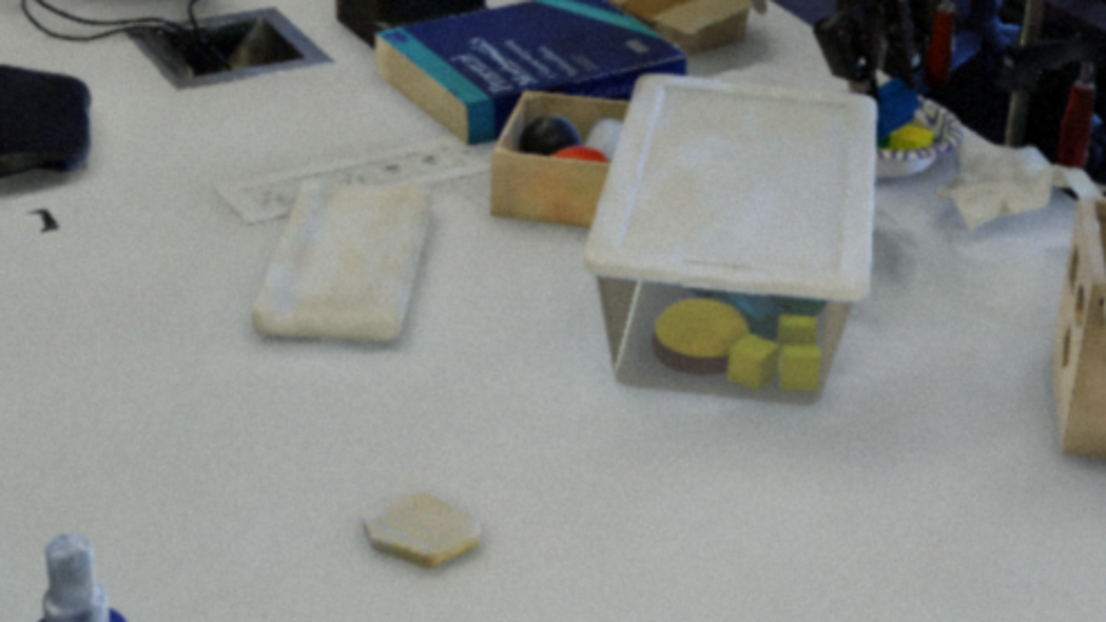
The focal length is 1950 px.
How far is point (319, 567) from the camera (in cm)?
124.7
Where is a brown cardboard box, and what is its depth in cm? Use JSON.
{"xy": [696, 5], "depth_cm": 199.1}
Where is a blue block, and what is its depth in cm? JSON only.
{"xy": [908, 101], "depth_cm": 175.5}
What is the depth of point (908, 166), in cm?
177.8
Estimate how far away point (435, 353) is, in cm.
148.0
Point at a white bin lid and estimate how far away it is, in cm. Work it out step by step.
Pixel: (781, 150)
Edge pixels: (607, 173), (873, 200)
Size in pixels = √((873 - 607)² + (200 - 173)²) = 267 px
Actual size ≈ 20.5 cm
Depth = focal length × actual size / size in pixels = 1950 × 20.5 / 267 = 149.7 cm
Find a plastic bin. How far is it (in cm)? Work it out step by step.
Pixel: (645, 344)
Edge pixels: (606, 330), (835, 354)
Size in pixels = √((835 - 606)² + (354 - 330)²) = 230 px
Actual size ≈ 16.8 cm
Depth = focal length × actual size / size in pixels = 1950 × 16.8 / 230 = 142.4 cm
